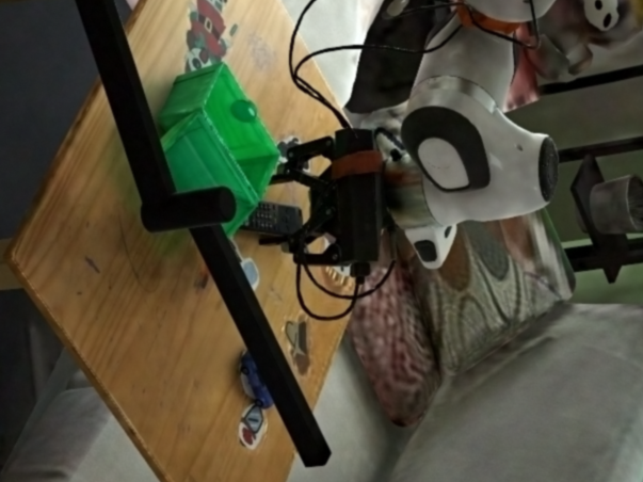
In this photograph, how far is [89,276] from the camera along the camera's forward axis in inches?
94.29

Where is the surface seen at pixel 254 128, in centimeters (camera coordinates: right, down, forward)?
(-7.2, -12.1, 260.4)

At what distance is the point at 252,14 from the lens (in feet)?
8.958

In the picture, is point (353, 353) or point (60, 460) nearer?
point (60, 460)

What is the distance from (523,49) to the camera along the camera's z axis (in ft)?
13.709

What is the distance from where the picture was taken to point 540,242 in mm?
3994

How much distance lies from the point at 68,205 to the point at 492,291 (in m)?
1.649

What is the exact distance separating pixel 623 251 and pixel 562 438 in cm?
71.6

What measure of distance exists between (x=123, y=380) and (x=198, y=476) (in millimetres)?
161

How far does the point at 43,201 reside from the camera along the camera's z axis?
92.29 inches

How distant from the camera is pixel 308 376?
2.740m

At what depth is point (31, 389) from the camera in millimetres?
3136

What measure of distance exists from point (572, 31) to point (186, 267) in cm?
179.5

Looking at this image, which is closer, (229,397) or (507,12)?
(507,12)

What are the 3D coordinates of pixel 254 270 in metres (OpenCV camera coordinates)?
(-0.074, 0.032, 2.667)

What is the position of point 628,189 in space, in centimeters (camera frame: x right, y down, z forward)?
(56.8, -9.6, 446.7)

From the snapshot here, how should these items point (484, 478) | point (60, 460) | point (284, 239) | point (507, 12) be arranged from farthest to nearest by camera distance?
point (484, 478), point (60, 460), point (284, 239), point (507, 12)

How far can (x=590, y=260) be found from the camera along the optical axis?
175.38 inches

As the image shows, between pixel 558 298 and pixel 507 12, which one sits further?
pixel 558 298

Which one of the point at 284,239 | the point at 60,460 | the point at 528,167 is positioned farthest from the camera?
the point at 60,460

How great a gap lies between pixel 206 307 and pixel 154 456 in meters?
0.196

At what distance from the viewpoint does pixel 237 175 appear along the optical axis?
100.30 inches

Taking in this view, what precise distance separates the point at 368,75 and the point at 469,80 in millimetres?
1352
